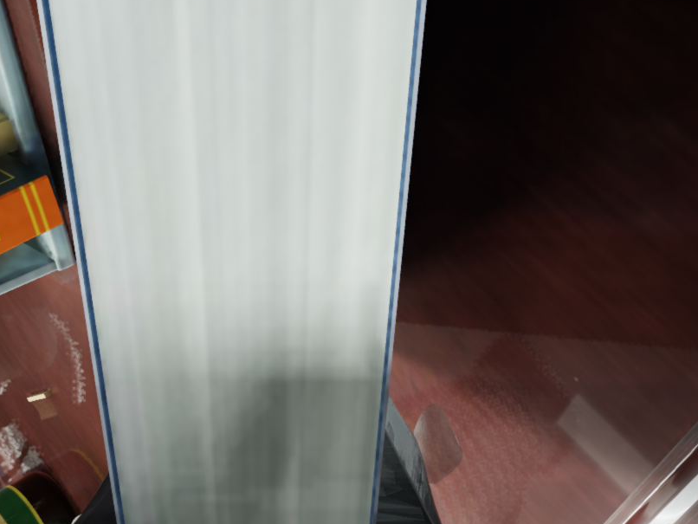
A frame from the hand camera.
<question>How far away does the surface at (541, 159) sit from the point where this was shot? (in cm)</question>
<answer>~19.0 centimeters</answer>
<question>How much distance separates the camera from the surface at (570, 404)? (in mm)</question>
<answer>~211 millimeters</answer>
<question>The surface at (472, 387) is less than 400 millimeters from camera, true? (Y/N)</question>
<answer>Y</answer>
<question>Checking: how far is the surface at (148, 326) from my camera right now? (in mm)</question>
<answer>~56 millimeters</answer>
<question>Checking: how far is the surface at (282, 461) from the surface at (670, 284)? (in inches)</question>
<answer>~5.2 inches</answer>
